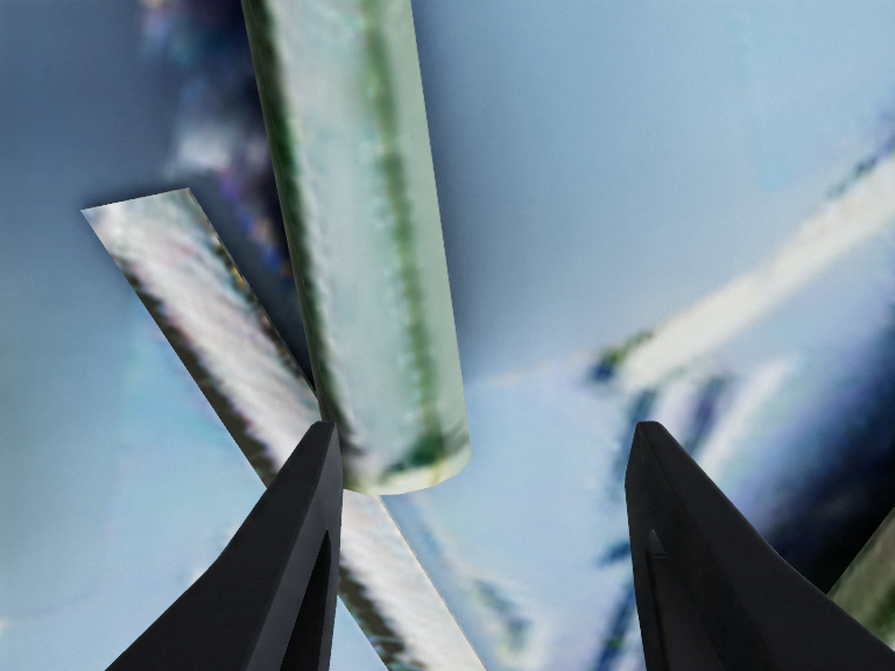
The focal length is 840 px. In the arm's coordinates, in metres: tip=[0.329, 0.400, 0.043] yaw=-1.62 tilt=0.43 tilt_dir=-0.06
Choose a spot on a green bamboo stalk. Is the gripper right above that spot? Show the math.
Green bamboo stalk: pixel (363, 157)
Going straight down, the gripper lands at: (470, 318)
Gap right in the picture ≈ -0.020 m
Gap up in the picture ≈ 0.038 m
Picture right, in the arm's axes = (cos(yaw), sin(yaw)) = (cos(-1.62), sin(-1.62)) = (-0.049, -0.999)
Picture up, in the arm's axes = (-sin(yaw), cos(yaw)) = (0.999, -0.049)
Move = gap right × picture right + gap up × picture up = -0.020 × (-0.049, -0.999) + 0.038 × (0.999, -0.049) = (0.039, 0.018) m
Target = tip + move = (0.329, 0.400) + (0.039, 0.018) = (0.368, 0.418) m
Distance to move = √(0.039² + 0.018²) = 0.043 m
Lined up (within 0.02 m)? 0.043 ≥ 0.02, so no
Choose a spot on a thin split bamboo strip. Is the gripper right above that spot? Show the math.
Thin split bamboo strip: pixel (167, 283)
Going straight down, the gripper lands at: (470, 318)
Gap right in the picture ≈ -0.066 m
Gap up in the picture ≈ 0.009 m
Picture right, in the arm's axes = (cos(yaw), sin(yaw)) = (cos(-1.62), sin(-1.62)) = (-0.049, -0.999)
Picture up, in the arm's axes = (-sin(yaw), cos(yaw)) = (0.999, -0.049)
Move = gap right × picture right + gap up × picture up = -0.066 × (-0.049, -0.999) + 0.009 × (0.999, -0.049) = (0.012, 0.065) m
Target = tip + move = (0.329, 0.400) + (0.012, 0.065) = (0.341, 0.465) m
Distance to move = √(0.012² + 0.065²) = 0.066 m
Lined up (within 0.02 m)? 0.066 ≥ 0.02, so no
